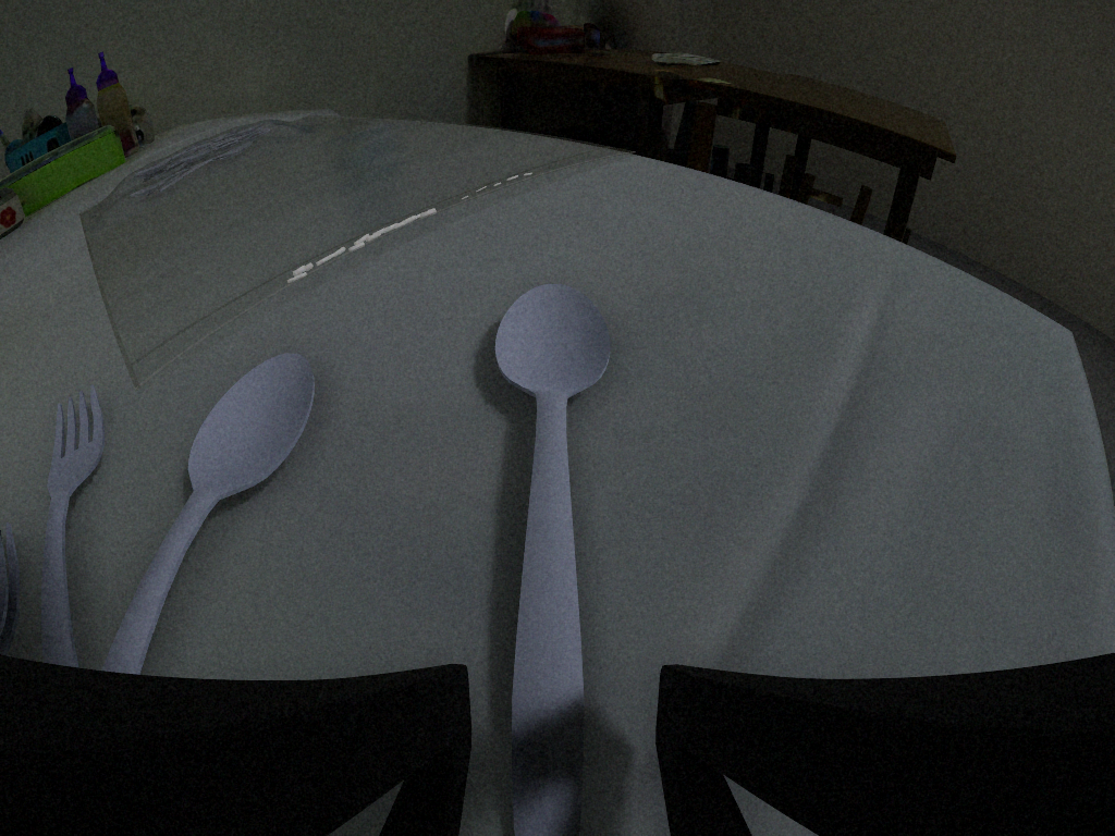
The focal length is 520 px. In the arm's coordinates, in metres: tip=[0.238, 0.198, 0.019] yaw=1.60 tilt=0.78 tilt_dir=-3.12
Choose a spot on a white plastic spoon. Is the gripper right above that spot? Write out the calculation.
White plastic spoon: at (555, 357)
Where the gripper would land: (563, 712)
Offset right in the picture ≈ -0.001 m
Offset up in the picture ≈ 0.096 m
Picture right, in the arm's axes = (cos(yaw), sin(yaw)) = (cos(1.60), sin(1.60)) = (-0.029, 1.000)
Picture up, in the arm's axes = (-sin(yaw), cos(yaw)) = (-1.000, -0.029)
Move = offset right × picture right + offset up × picture up = -0.001 × (-0.029, 1.000) + 0.096 × (-1.000, -0.029) = (-0.096, -0.004) m
Goal = tip + move = (0.238, 0.198) + (-0.096, -0.004) = (0.142, 0.194) m
Length of the move = √((-0.096)² + (-0.004)²) = 0.096 m
Lined up (within 0.02 m)? 0.096 ≥ 0.02, so no
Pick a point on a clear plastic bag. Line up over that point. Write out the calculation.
Clear plastic bag: at (227, 235)
Where the gripper would land: (563, 712)
Offset right in the picture ≈ -0.177 m
Offset up in the picture ≈ 0.210 m
Picture right, in the arm's axes = (cos(yaw), sin(yaw)) = (cos(1.60), sin(1.60)) = (-0.029, 1.000)
Picture up, in the arm's axes = (-sin(yaw), cos(yaw)) = (-1.000, -0.029)
Move = offset right × picture right + offset up × picture up = -0.177 × (-0.029, 1.000) + 0.210 × (-1.000, -0.029) = (-0.205, -0.183) m
Goal = tip + move = (0.238, 0.198) + (-0.205, -0.183) = (0.033, 0.015) m
Length of the move = √((-0.205)² + (-0.183)²) = 0.275 m
Lined up to begin with (within 0.02 m)? 0.275 ≥ 0.02, so no
